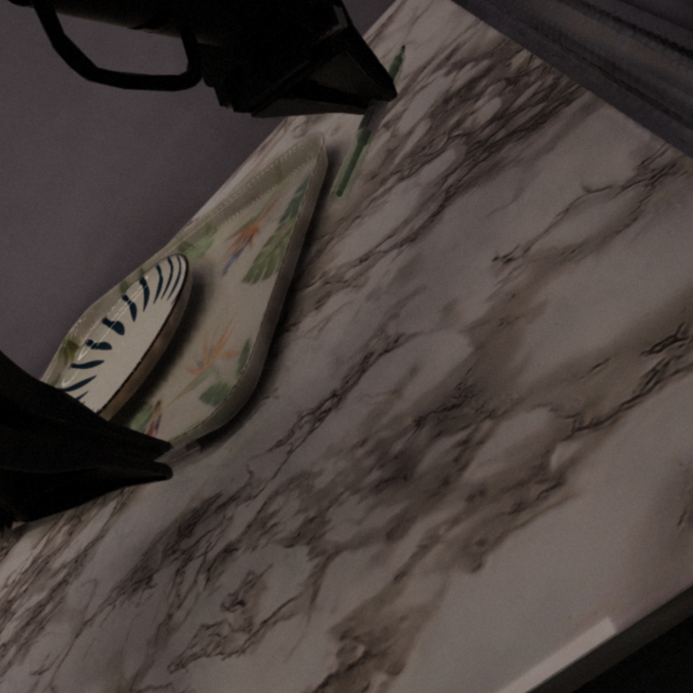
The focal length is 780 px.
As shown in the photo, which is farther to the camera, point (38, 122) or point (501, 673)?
point (38, 122)

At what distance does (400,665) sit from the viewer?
0.278 m

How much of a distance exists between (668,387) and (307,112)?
24.2cm

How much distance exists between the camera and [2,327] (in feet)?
3.102

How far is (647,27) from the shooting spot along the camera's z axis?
1.598 ft

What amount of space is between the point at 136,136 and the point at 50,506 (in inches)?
20.86

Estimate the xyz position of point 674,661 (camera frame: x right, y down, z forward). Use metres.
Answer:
(0.093, 0.090, 0.221)

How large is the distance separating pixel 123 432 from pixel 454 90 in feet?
1.060

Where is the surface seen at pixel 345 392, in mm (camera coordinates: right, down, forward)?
(0, 25, 415)

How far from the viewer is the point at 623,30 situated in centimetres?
52.6

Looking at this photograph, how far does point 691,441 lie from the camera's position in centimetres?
24.4

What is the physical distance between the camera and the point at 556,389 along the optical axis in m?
0.301

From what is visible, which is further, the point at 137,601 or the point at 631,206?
the point at 137,601

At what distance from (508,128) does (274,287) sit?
7.10 inches

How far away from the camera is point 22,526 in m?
0.687

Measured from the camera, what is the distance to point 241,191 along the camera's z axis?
28.60 inches

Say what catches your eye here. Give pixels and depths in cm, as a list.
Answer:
- white plate (103, 385): 71.0 cm
- pen (340, 185): 38.0 cm

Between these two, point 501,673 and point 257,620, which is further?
point 257,620
